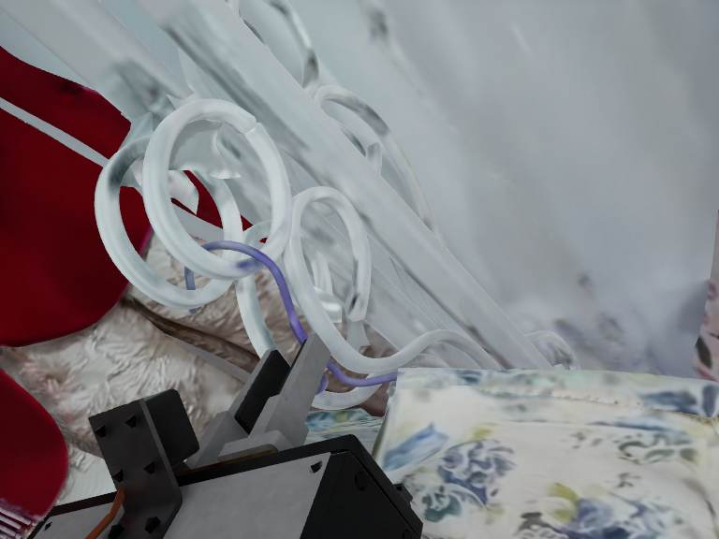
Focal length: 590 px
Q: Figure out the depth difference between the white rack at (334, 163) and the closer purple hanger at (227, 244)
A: 0.082 metres
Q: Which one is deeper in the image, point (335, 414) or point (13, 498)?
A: point (13, 498)
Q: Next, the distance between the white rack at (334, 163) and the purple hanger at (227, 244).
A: 0.107 metres
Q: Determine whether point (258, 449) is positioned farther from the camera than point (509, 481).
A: no
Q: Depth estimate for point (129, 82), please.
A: 0.307 metres
